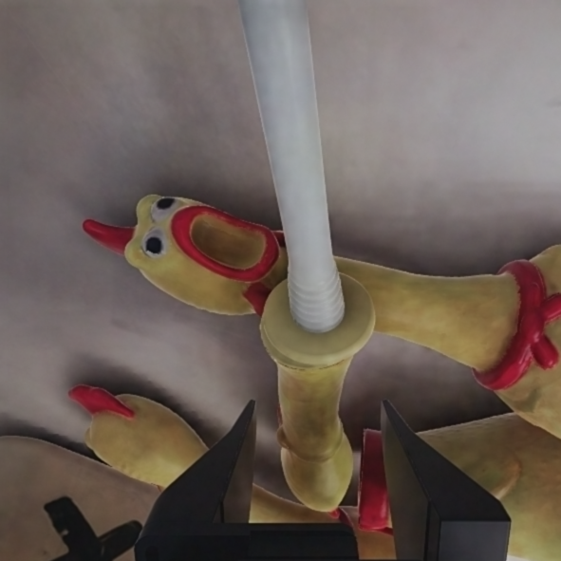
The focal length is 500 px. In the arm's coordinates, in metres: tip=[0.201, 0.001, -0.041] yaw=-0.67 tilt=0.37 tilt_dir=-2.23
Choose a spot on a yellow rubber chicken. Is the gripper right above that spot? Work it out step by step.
Yellow rubber chicken: at (122, 434)
Where the gripper would land: (318, 392)
Offset right in the image ≈ -0.091 m
Offset up in the image ≈ -0.019 m
Image right, in the arm's axes = (cos(yaw), sin(yaw)) = (cos(-0.67), sin(-0.67)) = (0.784, -0.621)
Image up, in the arm's axes = (-sin(yaw), cos(yaw)) = (0.621, 0.784)
Move = offset right · image right + offset up · image up = -0.091 · (0.784, -0.621) + (-0.019) · (0.621, 0.784) = (-0.083, 0.042) m
Target = tip + move = (0.201, 0.001) + (-0.083, 0.042) = (0.118, 0.043) m
Distance to move = √((-0.083)² + 0.042²) = 0.093 m
Lined up (within 0.02 m)? 0.093 ≥ 0.02, so no
